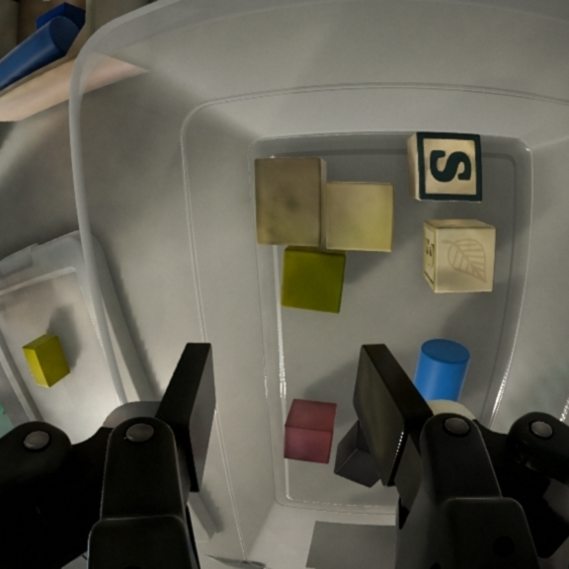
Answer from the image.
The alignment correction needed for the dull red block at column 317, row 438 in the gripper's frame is 25 millimeters right and 85 millimeters down.
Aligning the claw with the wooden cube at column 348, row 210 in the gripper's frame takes 30 millimeters right and 43 millimeters up.
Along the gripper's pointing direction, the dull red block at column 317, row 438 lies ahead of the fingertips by 62 millimeters.
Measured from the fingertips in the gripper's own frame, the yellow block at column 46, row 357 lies 186 millimeters left, 75 millimeters down and 130 millimeters forward.
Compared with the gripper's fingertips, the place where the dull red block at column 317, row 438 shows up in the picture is lower.
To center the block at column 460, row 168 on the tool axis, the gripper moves 78 millimeters right and 65 millimeters up.
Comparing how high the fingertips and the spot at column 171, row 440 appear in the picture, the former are higher.
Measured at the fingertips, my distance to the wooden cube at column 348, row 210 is 78 millimeters.
